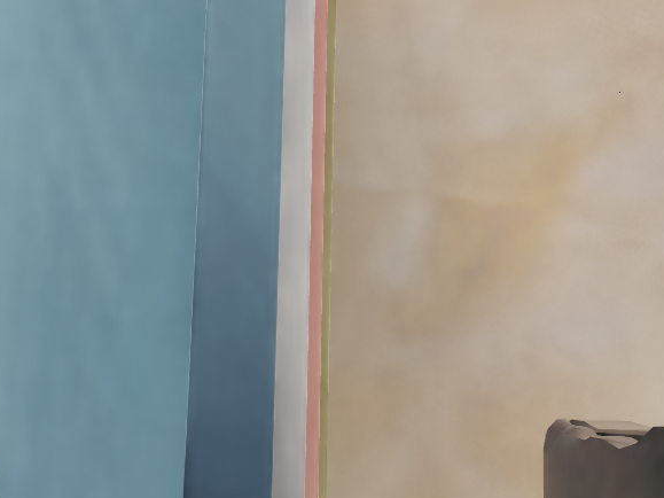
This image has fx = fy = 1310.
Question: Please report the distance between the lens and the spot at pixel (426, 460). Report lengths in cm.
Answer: It's about 29.8 centimetres away.

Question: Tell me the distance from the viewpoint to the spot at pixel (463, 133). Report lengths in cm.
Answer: Its depth is about 32.2 centimetres.

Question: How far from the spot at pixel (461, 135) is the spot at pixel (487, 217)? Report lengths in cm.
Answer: Approximately 2.2 centimetres.

